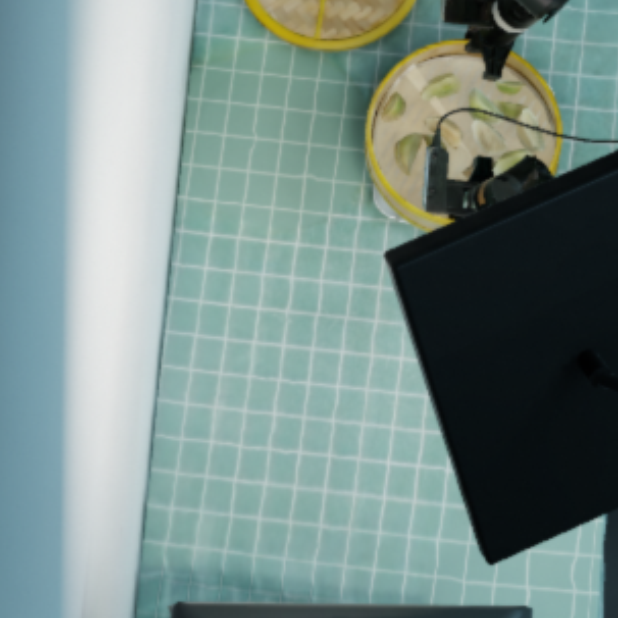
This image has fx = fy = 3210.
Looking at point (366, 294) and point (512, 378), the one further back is point (366, 294).
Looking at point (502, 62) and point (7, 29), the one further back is point (502, 62).
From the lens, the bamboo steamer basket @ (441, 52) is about 4.30 m away.
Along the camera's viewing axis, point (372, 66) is 4.38 m out.
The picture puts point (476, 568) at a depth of 4.20 m.
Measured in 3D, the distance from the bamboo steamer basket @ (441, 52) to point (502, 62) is 0.13 m.
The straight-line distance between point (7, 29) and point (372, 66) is 1.85 m.
